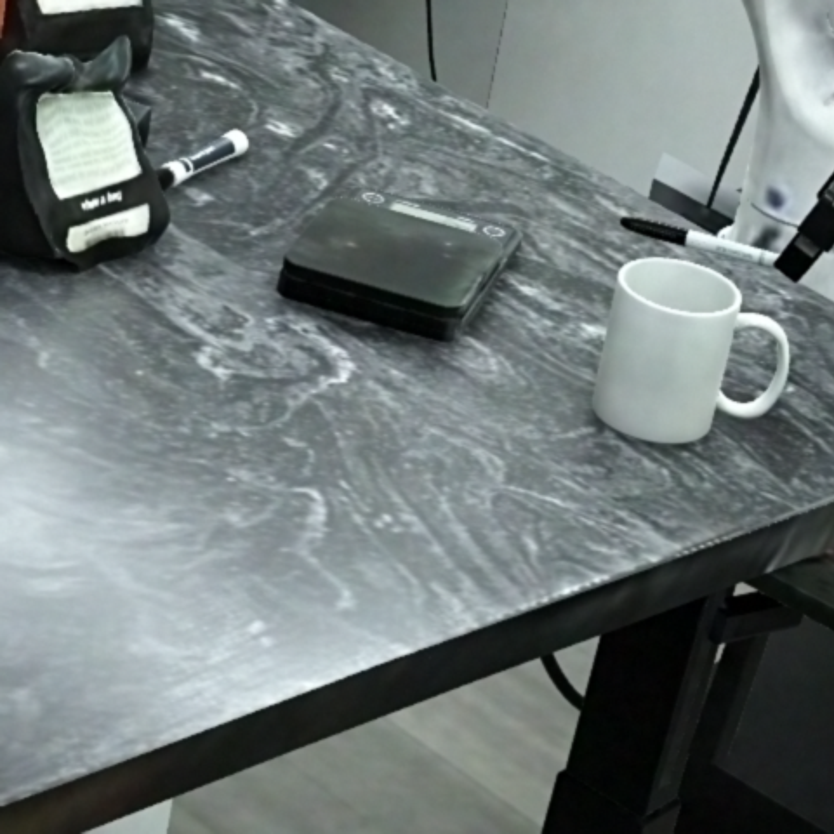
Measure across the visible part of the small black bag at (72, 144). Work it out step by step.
True size ≈ 14.4 cm
Edge pixels: (60, 57), (90, 267)
Size in pixels = √((90 − 60)² + (267 − 57)²) = 212 px
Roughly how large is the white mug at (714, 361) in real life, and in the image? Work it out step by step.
True size ≈ 12.2 cm
Edge pixels: (604, 338), (786, 376)
Size in pixels = √((786 − 604)² + (376 − 338)²) = 186 px
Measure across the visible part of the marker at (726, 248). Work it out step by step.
True size ≈ 6.5 cm
Edge pixels: (686, 237), (774, 261)
Size in pixels = √((774 − 686)² + (261 − 237)²) = 91 px
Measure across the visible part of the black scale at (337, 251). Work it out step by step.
True size ≈ 13.4 cm
Edge pixels: (300, 236), (491, 288)
Size in pixels = √((491 − 300)² + (288 − 236)²) = 198 px
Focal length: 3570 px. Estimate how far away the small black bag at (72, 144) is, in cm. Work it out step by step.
Distance = focal length × true size ÷ size in pixels = 3570 × 14.4 ÷ 212 = 242.5 cm
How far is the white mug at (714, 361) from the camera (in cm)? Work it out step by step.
Distance = focal length × true size ÷ size in pixels = 3570 × 12.2 ÷ 186 = 234.2 cm
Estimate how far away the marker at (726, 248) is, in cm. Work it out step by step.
Distance = focal length × true size ÷ size in pixels = 3570 × 6.5 ÷ 91 = 255.0 cm
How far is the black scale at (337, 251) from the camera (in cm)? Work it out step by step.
Distance = focal length × true size ÷ size in pixels = 3570 × 13.4 ÷ 198 = 241.6 cm
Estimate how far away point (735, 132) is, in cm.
297.2
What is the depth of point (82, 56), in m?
2.63
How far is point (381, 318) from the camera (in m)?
2.38
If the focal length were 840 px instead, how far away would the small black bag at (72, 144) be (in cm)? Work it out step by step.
Distance = focal length × true size ÷ size in pixels = 840 × 14.4 ÷ 212 = 57.1 cm
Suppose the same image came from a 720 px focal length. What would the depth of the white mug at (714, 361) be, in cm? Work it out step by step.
Distance = focal length × true size ÷ size in pixels = 720 × 12.2 ÷ 186 = 47.2 cm
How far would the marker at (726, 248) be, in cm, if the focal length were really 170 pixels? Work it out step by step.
Distance = focal length × true size ÷ size in pixels = 170 × 6.5 ÷ 91 = 12.1 cm
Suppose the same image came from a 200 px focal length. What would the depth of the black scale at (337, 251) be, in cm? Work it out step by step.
Distance = focal length × true size ÷ size in pixels = 200 × 13.4 ÷ 198 = 13.5 cm
